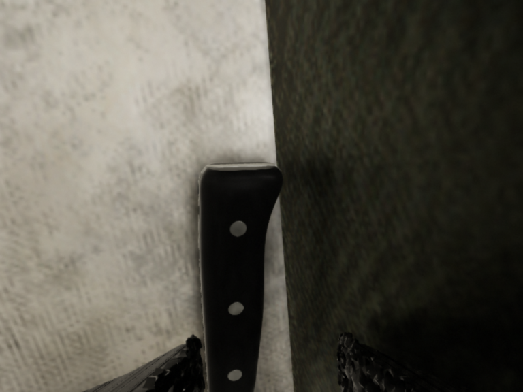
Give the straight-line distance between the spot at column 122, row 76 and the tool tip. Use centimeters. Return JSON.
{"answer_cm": 9.9}
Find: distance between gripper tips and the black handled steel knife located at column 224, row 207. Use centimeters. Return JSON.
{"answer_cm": 4.8}
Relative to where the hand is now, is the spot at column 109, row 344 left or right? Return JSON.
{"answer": "left"}
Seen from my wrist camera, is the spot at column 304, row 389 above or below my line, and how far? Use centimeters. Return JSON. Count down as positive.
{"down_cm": 4.7}
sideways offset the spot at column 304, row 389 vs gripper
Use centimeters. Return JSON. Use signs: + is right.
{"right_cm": 1.7}
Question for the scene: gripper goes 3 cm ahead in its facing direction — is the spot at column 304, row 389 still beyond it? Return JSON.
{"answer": true}
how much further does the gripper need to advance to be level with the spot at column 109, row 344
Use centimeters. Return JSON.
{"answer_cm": 3.2}
